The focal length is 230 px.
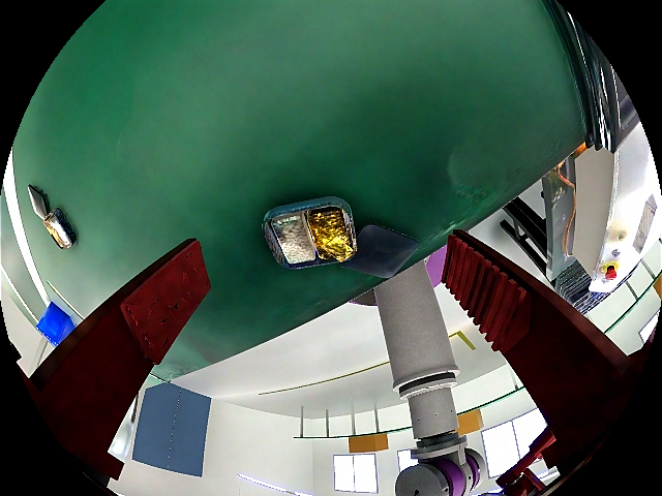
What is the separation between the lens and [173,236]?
0.405 ft

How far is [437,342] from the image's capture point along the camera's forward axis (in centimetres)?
43.7

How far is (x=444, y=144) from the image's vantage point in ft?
0.304

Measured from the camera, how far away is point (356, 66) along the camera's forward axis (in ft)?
0.233

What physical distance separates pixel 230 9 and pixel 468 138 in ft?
0.397

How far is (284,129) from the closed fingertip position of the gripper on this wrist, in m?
0.059

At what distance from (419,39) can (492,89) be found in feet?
0.140

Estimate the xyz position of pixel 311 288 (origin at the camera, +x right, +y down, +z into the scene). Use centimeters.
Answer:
(-1.3, 2.8, 15.9)

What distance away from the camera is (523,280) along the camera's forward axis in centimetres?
4.3

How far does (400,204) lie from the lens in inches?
4.53

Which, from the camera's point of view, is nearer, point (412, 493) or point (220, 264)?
point (220, 264)

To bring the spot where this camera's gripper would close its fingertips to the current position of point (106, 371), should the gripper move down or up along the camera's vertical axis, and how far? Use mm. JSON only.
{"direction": "down", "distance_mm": 22}

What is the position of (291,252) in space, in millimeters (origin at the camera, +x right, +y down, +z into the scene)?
(-21, 2, 122)

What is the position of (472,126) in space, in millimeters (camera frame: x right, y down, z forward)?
(68, -58, 85)

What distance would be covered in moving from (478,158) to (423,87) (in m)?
0.048

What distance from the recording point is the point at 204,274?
0.079 meters

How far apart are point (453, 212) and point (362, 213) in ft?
0.177

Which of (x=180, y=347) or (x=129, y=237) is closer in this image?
(x=129, y=237)

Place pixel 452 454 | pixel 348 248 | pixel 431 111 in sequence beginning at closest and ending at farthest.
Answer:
pixel 431 111, pixel 348 248, pixel 452 454

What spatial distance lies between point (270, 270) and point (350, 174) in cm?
8.0

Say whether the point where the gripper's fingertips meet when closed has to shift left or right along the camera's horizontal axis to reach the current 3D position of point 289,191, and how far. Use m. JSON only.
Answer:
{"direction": "left", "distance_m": 0.018}

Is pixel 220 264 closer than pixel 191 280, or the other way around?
pixel 191 280

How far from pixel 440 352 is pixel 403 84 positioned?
49.4cm

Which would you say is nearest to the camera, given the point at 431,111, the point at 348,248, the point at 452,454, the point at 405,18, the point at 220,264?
the point at 405,18

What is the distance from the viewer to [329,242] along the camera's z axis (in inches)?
4.61

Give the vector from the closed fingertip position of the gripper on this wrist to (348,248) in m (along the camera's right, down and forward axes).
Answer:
(0.011, -0.005, 0.037)

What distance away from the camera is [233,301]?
16.8cm
